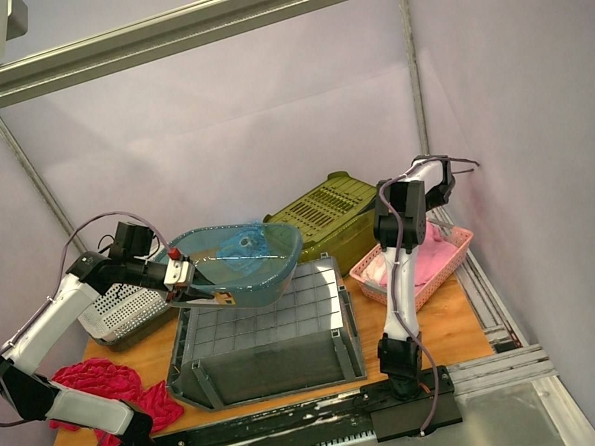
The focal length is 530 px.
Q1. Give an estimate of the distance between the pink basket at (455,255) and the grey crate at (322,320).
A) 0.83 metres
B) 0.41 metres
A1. B

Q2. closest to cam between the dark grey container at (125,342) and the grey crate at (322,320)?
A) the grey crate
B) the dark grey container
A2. A

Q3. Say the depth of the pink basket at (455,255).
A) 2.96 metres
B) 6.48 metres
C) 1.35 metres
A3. C

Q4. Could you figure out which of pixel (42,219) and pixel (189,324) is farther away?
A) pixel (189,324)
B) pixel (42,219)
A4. B

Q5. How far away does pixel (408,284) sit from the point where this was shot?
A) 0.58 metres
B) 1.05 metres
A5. B

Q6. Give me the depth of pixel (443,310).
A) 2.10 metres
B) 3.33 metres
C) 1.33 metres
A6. C

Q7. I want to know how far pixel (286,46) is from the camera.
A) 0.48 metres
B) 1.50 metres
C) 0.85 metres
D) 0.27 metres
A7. B

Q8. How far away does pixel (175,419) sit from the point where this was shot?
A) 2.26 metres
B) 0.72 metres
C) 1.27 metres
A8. C

